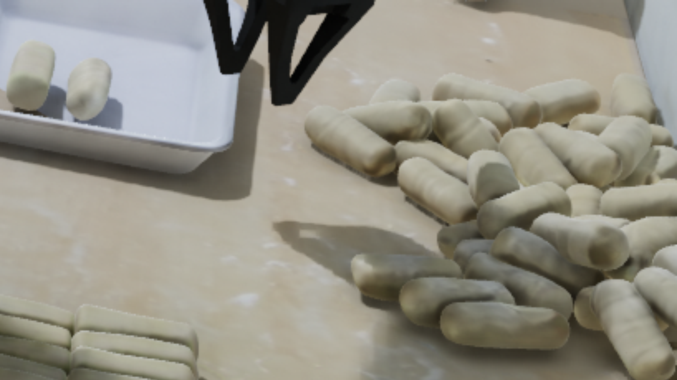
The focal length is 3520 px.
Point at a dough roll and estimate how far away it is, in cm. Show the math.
Location: (472, 319)
Edge pixels: (440, 325), (569, 325)
Apparent size = 569 − 440 = 129 px
True size ≈ 7.2 cm
Distance from the camera = focal length × true size ÷ apparent size = 3520 × 7.2 ÷ 129 = 196.5 cm
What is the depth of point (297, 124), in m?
2.156
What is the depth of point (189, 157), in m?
2.033
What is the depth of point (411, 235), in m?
2.034
